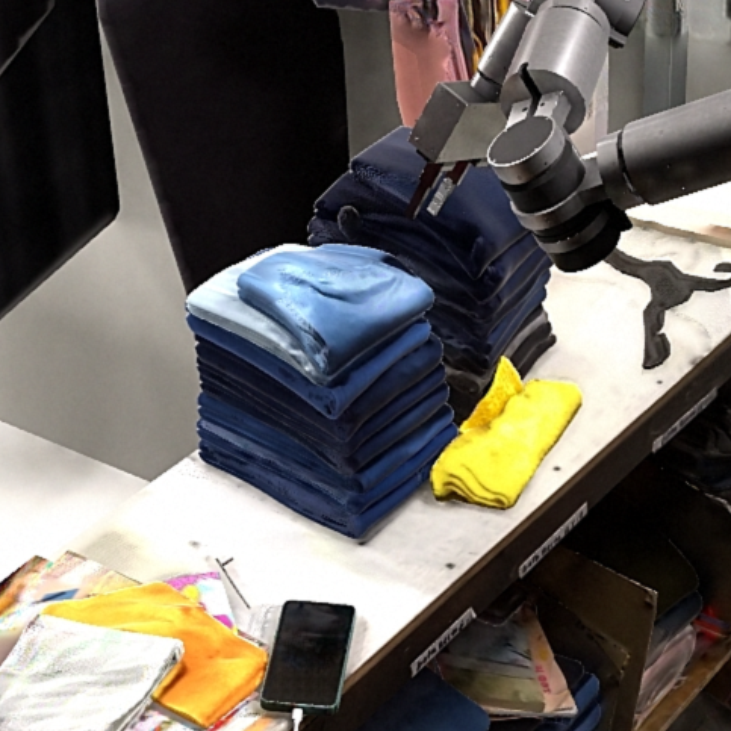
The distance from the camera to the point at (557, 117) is 199 centimeters.
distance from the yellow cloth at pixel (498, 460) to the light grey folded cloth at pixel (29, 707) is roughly 62 centimeters
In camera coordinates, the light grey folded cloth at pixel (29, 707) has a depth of 203 centimeters.
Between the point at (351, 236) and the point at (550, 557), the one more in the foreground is the point at (351, 236).
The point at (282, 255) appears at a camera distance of 228 centimeters.
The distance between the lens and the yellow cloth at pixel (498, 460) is 236 centimeters.
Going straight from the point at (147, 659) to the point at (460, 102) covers 65 centimeters.
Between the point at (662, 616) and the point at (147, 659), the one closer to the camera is the point at (147, 659).
